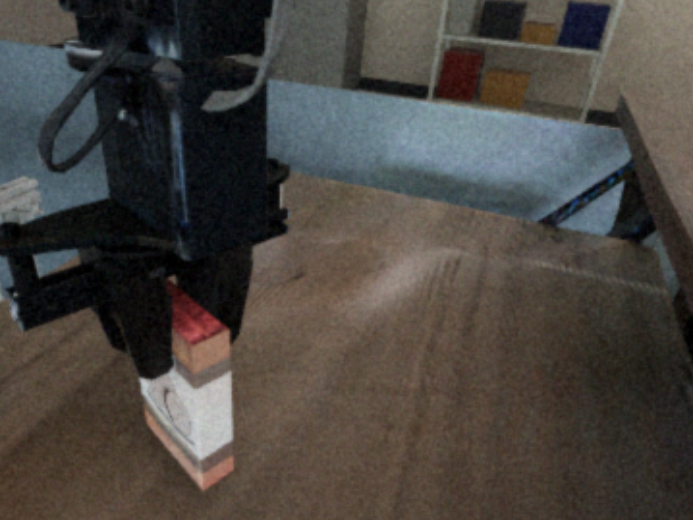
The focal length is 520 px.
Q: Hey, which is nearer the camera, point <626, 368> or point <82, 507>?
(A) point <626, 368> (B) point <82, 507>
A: (B) point <82, 507>
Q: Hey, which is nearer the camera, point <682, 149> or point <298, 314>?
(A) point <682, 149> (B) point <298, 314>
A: (A) point <682, 149>
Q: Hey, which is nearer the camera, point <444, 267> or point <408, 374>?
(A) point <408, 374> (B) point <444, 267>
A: (A) point <408, 374>
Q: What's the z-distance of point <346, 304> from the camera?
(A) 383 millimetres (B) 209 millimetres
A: (A) 383 millimetres
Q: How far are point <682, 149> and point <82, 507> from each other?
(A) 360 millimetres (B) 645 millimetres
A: (A) 360 millimetres
